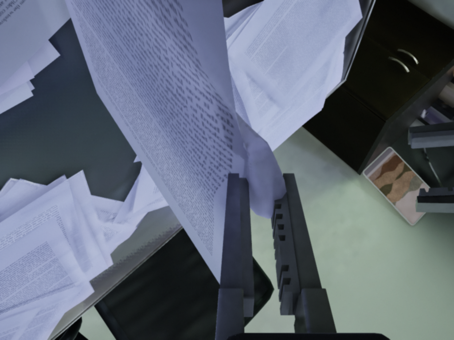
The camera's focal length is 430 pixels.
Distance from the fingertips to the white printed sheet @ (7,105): 28.8 cm.
